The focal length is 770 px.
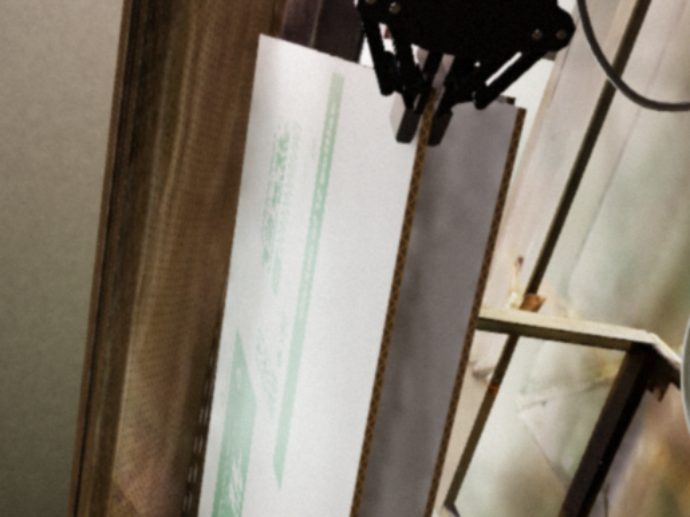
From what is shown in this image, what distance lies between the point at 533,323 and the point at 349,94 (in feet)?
2.639

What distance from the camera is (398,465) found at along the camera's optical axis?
1.456 feet

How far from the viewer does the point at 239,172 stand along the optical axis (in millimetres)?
974

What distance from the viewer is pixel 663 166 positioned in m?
1.442

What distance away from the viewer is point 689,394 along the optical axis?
33.41 inches

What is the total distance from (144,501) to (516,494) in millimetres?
1003

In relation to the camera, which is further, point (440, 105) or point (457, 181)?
point (457, 181)

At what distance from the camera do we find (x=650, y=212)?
146.8cm

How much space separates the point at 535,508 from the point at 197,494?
905mm

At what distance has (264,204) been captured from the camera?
71.2 centimetres

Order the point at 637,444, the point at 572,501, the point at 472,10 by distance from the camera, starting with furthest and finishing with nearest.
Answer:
the point at 572,501 > the point at 637,444 > the point at 472,10

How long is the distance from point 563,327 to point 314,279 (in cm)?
78.8

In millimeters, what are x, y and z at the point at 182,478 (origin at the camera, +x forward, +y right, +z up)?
(1179, -243, -330)

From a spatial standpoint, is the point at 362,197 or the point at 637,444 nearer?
the point at 362,197

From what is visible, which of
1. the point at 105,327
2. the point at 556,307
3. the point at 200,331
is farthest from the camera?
the point at 556,307

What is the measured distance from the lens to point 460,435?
1.854 m

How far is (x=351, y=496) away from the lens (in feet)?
1.252

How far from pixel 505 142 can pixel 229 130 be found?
0.630 meters

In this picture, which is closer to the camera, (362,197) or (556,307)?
(362,197)

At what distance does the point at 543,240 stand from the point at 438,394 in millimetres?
1213

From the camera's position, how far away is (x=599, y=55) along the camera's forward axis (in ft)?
0.871

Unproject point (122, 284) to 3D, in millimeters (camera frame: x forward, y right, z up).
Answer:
(965, -276, -32)

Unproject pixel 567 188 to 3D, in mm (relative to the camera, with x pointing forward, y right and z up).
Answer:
(1497, 436, 138)
